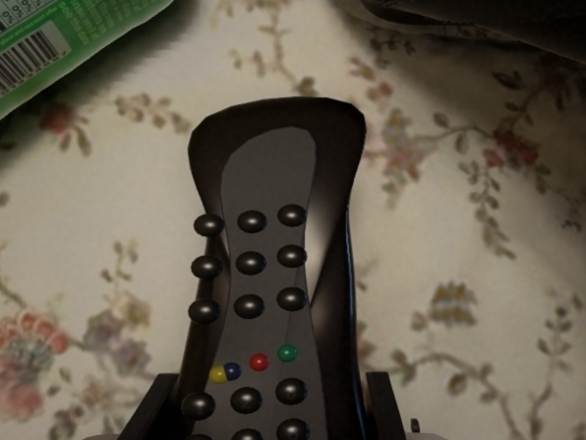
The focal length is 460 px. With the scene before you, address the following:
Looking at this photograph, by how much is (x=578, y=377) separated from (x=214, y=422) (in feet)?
0.51

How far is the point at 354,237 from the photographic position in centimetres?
18.9

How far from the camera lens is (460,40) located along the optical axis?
8.82 inches

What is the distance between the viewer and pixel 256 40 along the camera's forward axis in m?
0.21

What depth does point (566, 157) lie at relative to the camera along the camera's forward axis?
21.2 cm

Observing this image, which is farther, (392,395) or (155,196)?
(155,196)

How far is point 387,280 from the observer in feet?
0.60

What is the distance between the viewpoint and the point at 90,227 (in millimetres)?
184

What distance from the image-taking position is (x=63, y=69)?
0.17m

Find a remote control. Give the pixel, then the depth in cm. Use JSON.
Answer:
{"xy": [252, 331], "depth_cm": 12.6}

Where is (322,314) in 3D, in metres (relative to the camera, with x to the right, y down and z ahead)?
(0.009, 0.026, 0.128)

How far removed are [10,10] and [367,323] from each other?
0.526 ft

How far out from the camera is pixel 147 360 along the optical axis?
17.3cm

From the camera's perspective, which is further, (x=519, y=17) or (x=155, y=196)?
(x=155, y=196)

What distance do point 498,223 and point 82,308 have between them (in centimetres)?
17.3

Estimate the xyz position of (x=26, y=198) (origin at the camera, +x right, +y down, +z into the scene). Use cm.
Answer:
(-10.5, -0.9, 18.6)

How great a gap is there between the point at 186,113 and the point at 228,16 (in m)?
0.05

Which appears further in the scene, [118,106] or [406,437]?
[118,106]
